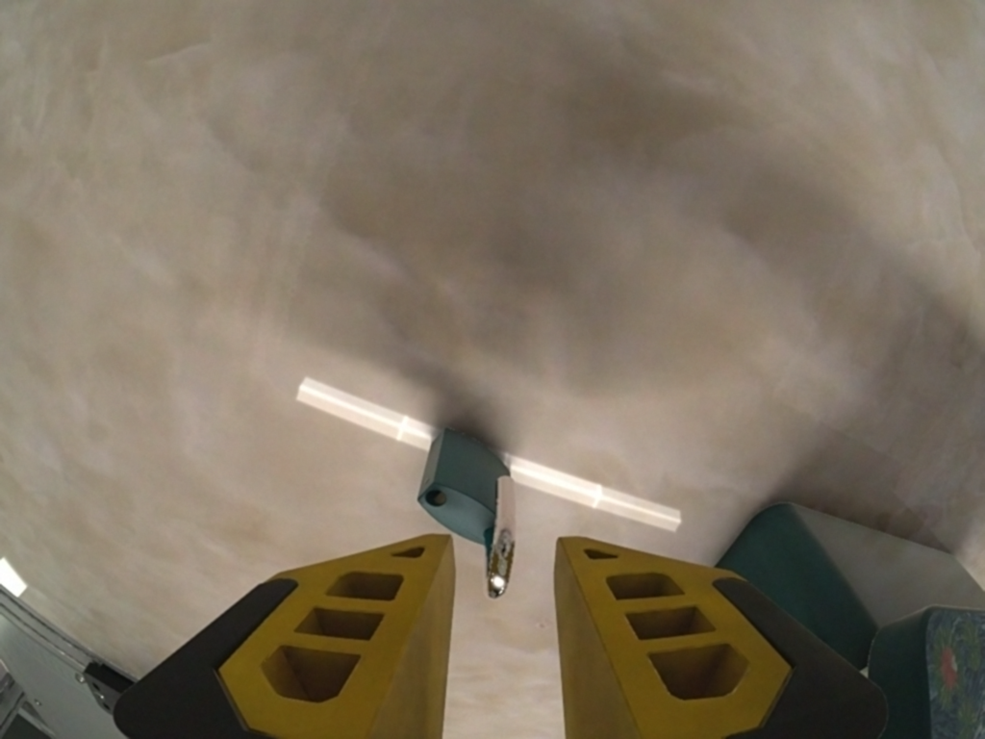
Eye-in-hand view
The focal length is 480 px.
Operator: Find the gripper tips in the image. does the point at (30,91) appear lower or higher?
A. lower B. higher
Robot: B
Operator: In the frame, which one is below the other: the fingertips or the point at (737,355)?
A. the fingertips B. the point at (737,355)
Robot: A
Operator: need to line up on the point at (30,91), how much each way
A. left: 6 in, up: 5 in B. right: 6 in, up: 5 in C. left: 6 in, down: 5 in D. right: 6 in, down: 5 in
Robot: A
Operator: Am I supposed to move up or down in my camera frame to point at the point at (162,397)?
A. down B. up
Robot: B
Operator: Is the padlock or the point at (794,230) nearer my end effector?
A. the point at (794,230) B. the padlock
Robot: B
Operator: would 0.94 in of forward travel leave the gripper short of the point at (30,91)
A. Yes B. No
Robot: A
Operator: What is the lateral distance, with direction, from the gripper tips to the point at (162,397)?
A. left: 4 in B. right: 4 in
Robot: A
